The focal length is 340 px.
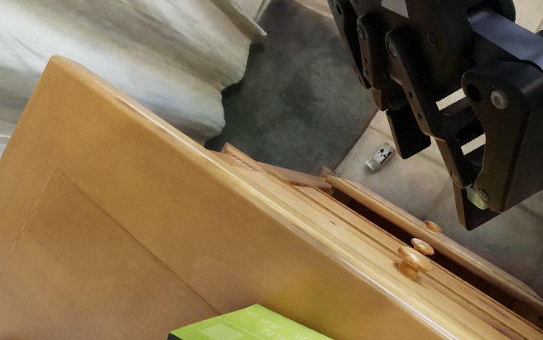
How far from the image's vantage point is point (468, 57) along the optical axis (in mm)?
92

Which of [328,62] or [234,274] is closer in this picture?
[234,274]

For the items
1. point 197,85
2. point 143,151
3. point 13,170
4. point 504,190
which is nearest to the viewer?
point 504,190

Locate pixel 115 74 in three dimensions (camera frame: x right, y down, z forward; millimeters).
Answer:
(-365, -234, 903)

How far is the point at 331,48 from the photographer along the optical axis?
1191 mm

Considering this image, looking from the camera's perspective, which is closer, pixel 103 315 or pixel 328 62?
pixel 103 315

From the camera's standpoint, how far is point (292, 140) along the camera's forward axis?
4.030 feet

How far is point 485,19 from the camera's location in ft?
0.28

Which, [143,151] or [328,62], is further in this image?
[328,62]

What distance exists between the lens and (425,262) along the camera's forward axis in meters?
0.34

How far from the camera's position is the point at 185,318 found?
26.9 cm

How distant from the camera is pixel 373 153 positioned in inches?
42.68

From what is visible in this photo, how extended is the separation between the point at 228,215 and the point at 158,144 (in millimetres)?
91

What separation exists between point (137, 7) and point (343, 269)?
33.71 inches

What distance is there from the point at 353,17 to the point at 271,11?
1.28 meters

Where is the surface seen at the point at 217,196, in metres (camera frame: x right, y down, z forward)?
(-0.037, 0.019, 0.267)

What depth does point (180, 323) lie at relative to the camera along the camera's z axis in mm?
270

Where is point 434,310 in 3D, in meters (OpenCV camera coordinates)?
(0.103, 0.087, 0.197)

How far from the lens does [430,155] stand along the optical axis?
993 millimetres

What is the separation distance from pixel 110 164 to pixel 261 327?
204 mm

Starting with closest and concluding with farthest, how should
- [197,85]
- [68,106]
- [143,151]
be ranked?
[143,151], [68,106], [197,85]

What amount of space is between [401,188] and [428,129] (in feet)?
3.22

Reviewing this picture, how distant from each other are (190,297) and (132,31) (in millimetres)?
848
